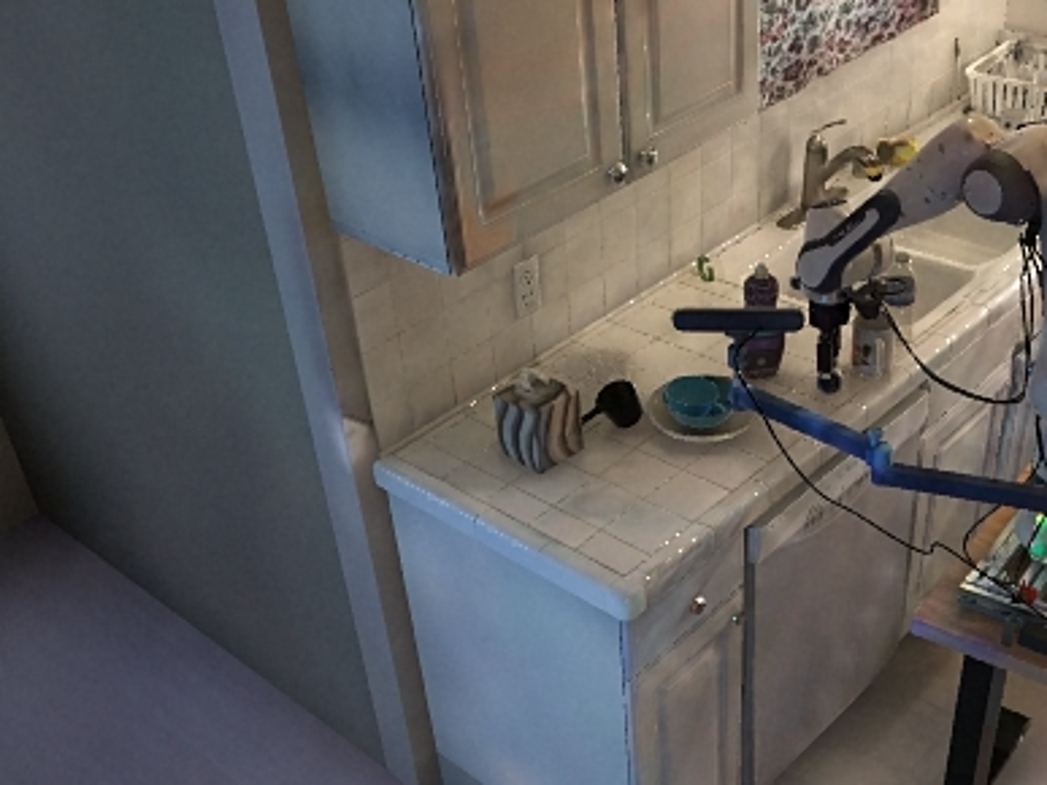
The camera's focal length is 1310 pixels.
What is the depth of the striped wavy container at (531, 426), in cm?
243.1
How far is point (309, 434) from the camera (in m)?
2.503
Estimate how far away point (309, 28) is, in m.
1.954
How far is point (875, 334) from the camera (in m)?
2.509
